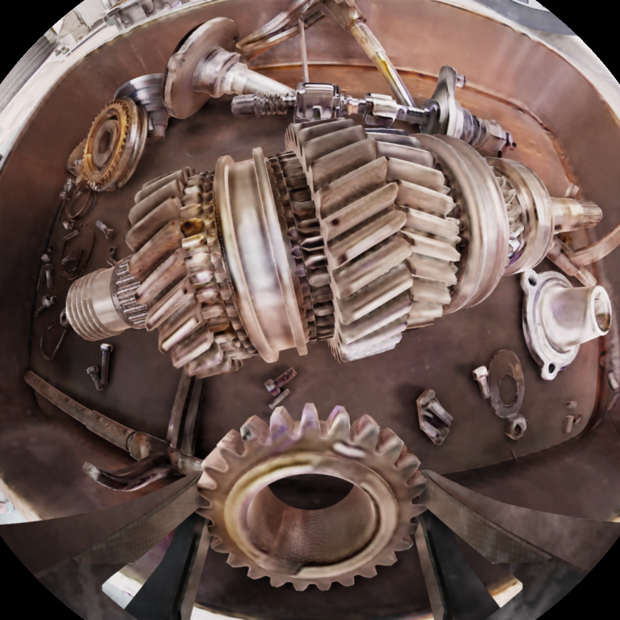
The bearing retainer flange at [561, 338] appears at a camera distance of 12.5 cm.
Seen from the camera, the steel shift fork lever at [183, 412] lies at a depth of 14.1 cm.
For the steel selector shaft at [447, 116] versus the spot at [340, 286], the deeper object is the steel selector shaft at [447, 116].
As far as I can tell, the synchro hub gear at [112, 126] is 14.5 cm from the camera.
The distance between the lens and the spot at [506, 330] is 15.4 cm.
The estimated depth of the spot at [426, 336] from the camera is 15.7 cm.
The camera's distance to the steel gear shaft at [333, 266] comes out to 6.9 cm.
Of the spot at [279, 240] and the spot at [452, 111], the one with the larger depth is the spot at [452, 111].
